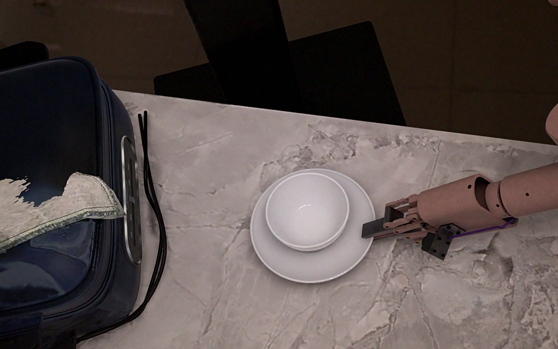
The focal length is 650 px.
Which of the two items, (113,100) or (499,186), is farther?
(113,100)

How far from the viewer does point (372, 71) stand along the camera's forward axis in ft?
5.079

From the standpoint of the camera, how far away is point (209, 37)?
1046 mm

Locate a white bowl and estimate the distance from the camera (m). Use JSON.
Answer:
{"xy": [307, 224], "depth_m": 0.920}

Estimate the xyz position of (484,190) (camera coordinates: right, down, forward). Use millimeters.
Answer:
(232, 18, 734)

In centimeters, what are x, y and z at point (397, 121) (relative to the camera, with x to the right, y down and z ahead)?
(26.9, -11.9, 147.5)

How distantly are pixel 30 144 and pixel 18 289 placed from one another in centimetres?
19.5

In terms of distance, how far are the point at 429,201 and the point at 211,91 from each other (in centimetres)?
93.6

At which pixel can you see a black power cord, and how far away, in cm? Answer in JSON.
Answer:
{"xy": [148, 194], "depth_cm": 98.0}

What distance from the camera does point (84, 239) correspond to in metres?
0.810

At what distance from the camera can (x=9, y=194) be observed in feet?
2.718

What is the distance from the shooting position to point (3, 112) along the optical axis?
0.894m

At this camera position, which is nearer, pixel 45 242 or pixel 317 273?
pixel 45 242

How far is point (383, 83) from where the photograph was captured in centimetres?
152.7

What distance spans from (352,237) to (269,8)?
38.1cm

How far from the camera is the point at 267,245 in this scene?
913mm

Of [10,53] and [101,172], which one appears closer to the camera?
[101,172]

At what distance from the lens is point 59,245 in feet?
2.603

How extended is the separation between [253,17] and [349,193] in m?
0.322
